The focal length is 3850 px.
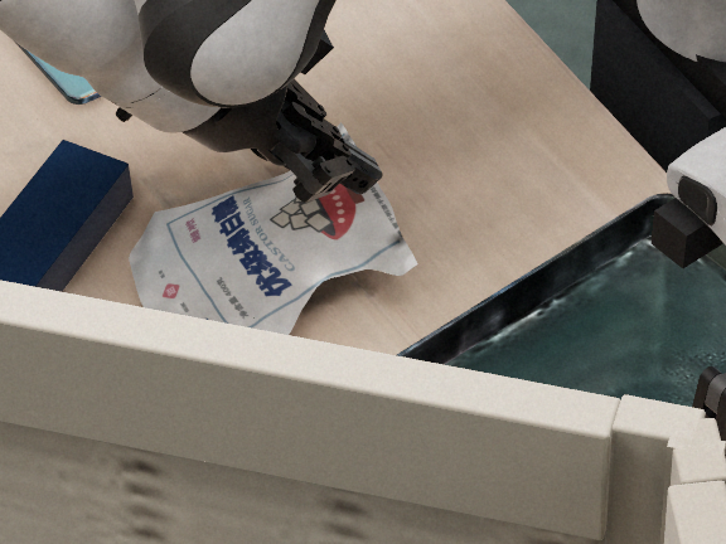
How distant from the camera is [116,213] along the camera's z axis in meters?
2.524

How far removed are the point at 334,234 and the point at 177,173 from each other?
0.486 ft

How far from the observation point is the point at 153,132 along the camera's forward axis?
2.588m

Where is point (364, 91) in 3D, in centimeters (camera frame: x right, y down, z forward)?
(0.1, -12.3, 262.0)

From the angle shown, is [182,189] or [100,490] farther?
[182,189]

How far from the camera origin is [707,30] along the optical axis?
2601 mm

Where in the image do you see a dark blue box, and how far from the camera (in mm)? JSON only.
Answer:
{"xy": [85, 180], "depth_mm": 2506}

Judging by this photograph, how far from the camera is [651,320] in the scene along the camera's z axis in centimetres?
246.5

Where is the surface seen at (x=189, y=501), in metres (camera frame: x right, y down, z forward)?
(-0.052, 0.069, 1.147)

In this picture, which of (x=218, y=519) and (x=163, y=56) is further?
(x=163, y=56)

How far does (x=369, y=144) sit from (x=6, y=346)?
1.487 m

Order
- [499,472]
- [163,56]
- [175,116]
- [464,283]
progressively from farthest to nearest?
[464,283]
[175,116]
[163,56]
[499,472]

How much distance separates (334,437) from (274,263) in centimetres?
136.1

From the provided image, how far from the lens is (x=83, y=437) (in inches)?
44.25

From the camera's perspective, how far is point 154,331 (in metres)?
1.094

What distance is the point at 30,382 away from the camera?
3.649 ft

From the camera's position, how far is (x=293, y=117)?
93.77 inches

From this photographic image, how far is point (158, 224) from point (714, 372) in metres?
0.569
